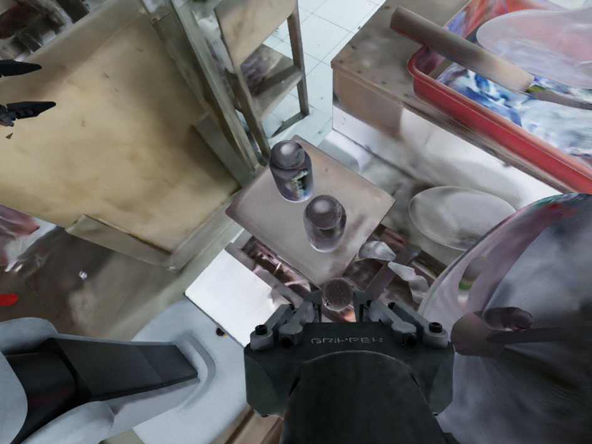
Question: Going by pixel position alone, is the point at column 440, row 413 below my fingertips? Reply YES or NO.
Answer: YES.

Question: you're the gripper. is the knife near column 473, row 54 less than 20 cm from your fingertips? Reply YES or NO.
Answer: NO

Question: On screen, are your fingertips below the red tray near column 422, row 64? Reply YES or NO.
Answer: YES.

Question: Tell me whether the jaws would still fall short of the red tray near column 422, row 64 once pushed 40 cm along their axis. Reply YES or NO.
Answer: NO

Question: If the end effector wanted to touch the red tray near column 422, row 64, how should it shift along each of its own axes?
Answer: Shift 14.2 cm right, 29.7 cm up and 20.8 cm forward.

